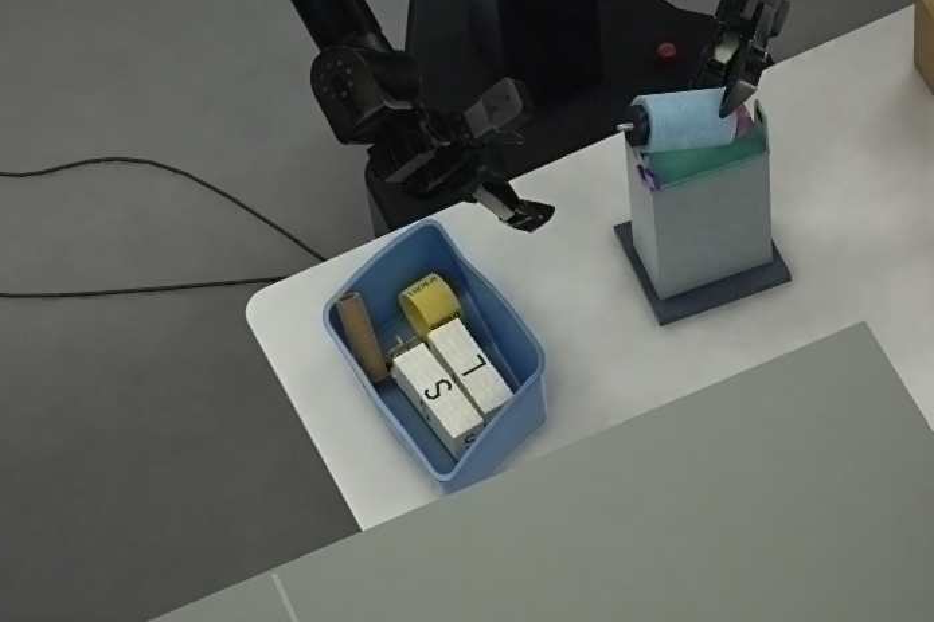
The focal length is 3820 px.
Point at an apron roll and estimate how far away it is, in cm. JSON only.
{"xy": [667, 117], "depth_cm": 447.9}
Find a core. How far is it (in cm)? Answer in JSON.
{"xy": [367, 351], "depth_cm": 469.6}
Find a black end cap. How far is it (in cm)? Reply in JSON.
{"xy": [633, 116], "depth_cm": 449.1}
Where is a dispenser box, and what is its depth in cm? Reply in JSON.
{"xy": [696, 239], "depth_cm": 467.6}
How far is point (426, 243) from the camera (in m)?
4.752
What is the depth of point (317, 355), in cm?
476.8
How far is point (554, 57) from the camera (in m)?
5.482
